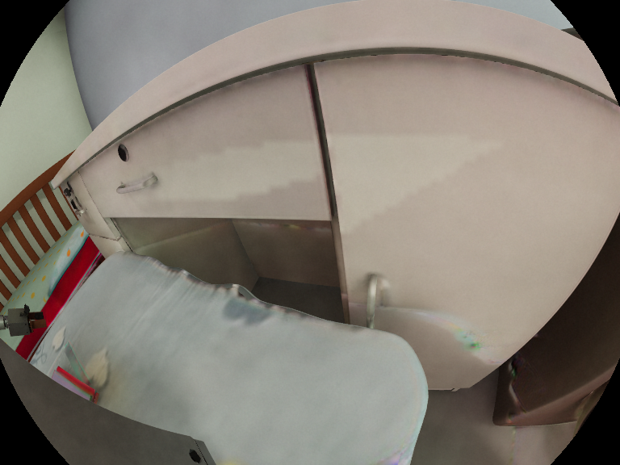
Input: Where along the depth axis is the pale cabinet door seen at (429, 261), counting from the camera (mm)?
Output: 181 mm
Input: Where along the depth axis is pixel (145, 336), counting from the camera (mm)?
Output: 228 mm
Input: Where along the depth axis is pixel (311, 372), counting from the camera (mm)?
Output: 178 mm
Input: Where along the depth axis is pixel (362, 165), counting from the camera (mm)?
Output: 148 mm
Input: Where along the depth axis is pixel (320, 30), counting from the camera (mm)?
Output: 85 mm
Input: Where along the depth axis is pixel (152, 211), counting from the camera (mm)?
Output: 263 mm
